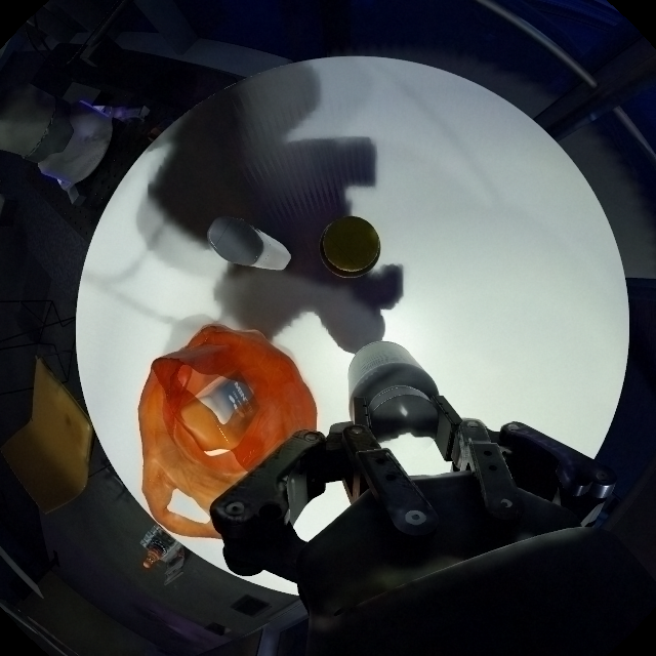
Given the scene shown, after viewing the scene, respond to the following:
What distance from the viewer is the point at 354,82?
0.896 ft

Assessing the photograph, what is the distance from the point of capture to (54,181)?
0.414m

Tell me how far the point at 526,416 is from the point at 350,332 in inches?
10.89

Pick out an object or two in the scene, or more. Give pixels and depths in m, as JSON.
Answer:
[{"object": "white shampoo bottle", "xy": [282, 259], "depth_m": 0.272}, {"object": "yellow chair", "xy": [58, 427], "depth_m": 0.792}]

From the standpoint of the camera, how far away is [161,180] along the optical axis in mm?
302

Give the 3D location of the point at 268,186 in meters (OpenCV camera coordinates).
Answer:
(-0.067, -0.159, 0.301)

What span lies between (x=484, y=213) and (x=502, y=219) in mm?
26

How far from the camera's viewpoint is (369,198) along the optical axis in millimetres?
299

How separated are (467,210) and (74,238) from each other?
715mm

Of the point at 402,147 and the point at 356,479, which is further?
the point at 402,147

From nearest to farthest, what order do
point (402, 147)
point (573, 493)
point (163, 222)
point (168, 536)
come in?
point (573, 493) → point (402, 147) → point (163, 222) → point (168, 536)

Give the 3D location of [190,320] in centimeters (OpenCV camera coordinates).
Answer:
(-16.6, -0.9, 33.0)

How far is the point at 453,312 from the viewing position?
1.036 feet

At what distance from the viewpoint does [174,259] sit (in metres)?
0.319

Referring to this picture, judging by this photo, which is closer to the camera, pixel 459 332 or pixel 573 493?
pixel 573 493

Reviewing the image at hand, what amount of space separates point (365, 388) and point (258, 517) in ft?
0.343

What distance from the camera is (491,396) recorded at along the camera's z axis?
0.331 meters

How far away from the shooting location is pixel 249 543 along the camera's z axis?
6.4 centimetres
